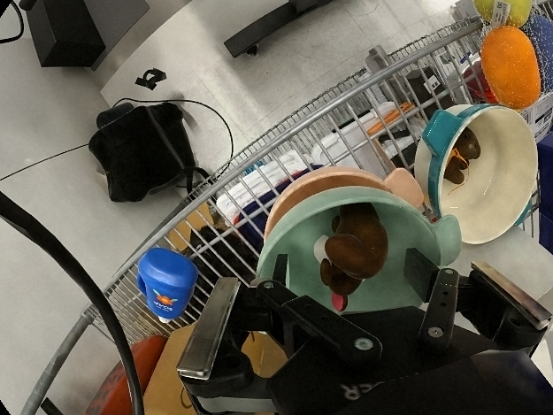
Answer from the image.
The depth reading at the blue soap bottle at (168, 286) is 23.3cm.
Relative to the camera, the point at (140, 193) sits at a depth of 67.3cm.
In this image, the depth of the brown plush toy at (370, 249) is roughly 12.2cm.
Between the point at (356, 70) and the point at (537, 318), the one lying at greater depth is the point at (356, 70).
